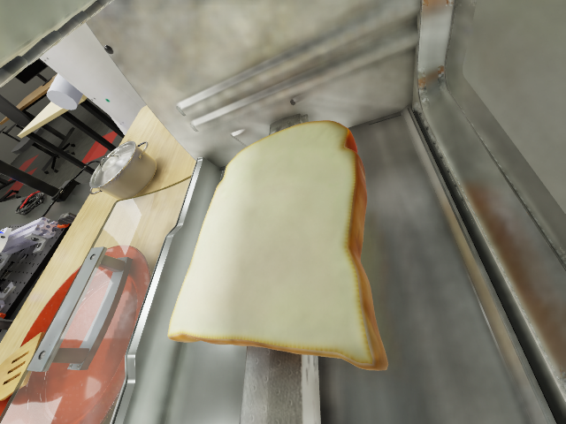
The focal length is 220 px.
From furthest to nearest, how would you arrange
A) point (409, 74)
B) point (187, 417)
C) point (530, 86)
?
point (409, 74)
point (187, 417)
point (530, 86)

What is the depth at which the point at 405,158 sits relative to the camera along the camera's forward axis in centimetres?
16.3

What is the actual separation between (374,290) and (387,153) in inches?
4.12

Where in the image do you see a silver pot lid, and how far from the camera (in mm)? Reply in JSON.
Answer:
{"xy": [106, 166], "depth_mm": 451}

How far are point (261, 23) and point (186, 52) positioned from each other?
5.6 cm

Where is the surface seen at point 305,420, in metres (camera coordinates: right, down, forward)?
(0.009, 0.083, 0.088)

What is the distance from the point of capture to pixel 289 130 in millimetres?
152

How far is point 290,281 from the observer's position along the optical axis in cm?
9.3

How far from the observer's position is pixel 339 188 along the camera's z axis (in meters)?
0.10

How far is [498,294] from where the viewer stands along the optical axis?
0.11 m

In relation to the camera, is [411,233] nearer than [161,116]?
Yes

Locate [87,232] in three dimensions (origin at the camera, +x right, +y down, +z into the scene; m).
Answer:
(-0.412, 0.044, 0.468)

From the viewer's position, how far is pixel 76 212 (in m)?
0.70

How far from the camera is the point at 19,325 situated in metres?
0.40

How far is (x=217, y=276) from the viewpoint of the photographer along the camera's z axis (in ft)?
0.39

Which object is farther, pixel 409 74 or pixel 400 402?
pixel 409 74

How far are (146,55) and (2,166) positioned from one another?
899mm

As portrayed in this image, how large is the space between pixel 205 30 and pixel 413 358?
222 millimetres
